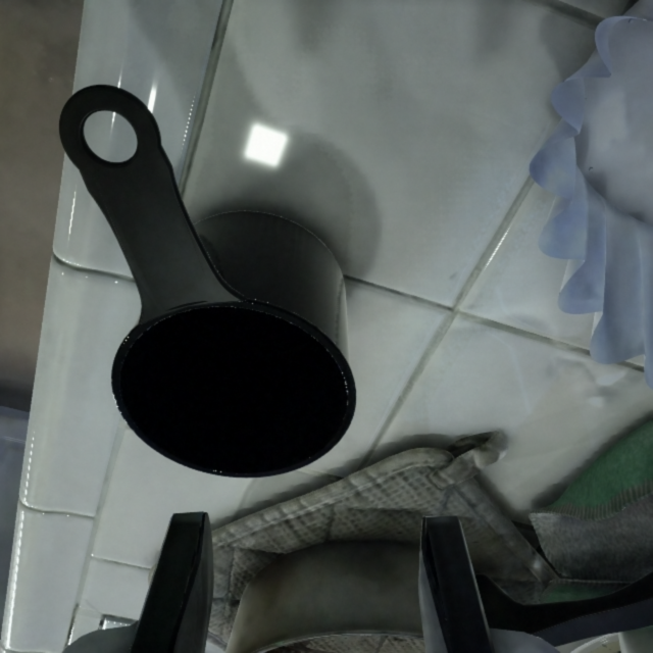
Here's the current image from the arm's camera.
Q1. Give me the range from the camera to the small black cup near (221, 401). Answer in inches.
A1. ~10.5 inches

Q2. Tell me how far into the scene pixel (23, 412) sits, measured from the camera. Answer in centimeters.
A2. ~161.9 centimeters

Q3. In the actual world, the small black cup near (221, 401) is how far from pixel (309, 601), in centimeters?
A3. ~11.9 centimeters

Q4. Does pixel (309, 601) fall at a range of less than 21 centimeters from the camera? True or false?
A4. false

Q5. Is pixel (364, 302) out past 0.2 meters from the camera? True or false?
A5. true

